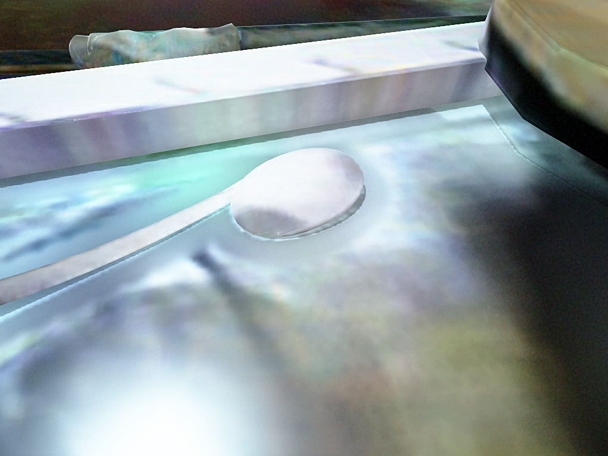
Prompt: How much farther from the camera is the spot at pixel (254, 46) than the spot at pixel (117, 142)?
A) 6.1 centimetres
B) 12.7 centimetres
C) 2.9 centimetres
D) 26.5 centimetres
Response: C)

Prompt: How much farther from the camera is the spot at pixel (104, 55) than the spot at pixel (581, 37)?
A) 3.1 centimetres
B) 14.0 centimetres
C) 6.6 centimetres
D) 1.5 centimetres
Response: A)

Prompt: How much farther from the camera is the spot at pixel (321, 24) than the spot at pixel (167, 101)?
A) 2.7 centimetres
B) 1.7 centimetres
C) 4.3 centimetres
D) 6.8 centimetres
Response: C)

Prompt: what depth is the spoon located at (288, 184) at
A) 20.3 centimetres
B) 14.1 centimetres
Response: B)

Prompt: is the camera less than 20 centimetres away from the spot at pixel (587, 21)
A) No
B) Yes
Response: B)

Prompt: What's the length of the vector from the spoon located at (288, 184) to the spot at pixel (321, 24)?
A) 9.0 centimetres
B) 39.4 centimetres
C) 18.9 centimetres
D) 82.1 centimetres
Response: A)

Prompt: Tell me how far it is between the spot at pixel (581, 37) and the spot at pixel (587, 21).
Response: 1.3 centimetres

